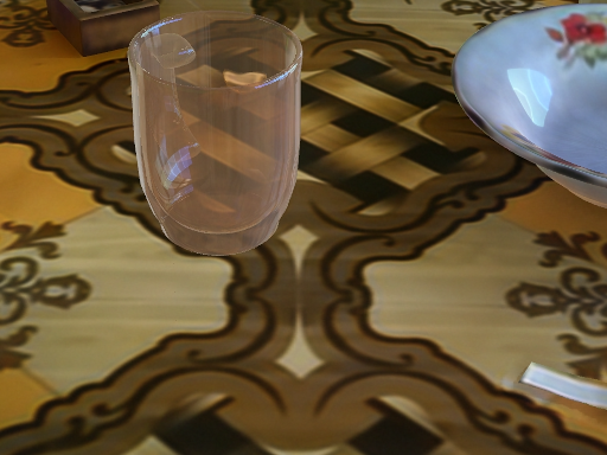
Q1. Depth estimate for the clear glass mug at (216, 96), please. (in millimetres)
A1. 477 mm

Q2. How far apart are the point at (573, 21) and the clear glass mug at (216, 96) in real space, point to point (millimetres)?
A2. 255 mm

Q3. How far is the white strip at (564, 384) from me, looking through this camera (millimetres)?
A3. 473 mm

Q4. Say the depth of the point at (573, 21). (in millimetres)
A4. 643 mm

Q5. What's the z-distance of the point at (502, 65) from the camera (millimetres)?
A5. 609 mm

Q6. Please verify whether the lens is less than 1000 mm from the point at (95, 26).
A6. yes

